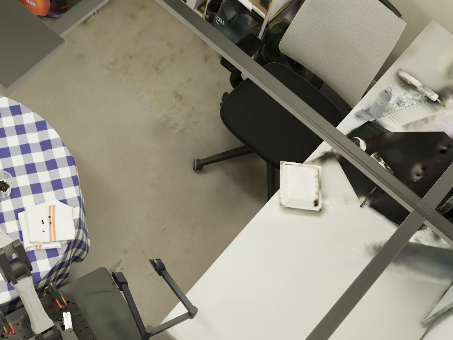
What's the depth of the screwdriver in this frame in feet?

13 ft.

What's the depth of the white towel in this frame in feet?

11 ft.

What's the depth of the water bottle in this frame in feet?

12 ft.

What's the depth of the clear plastic measuring cup near (9, 177) in this frame in feet?

11 ft.

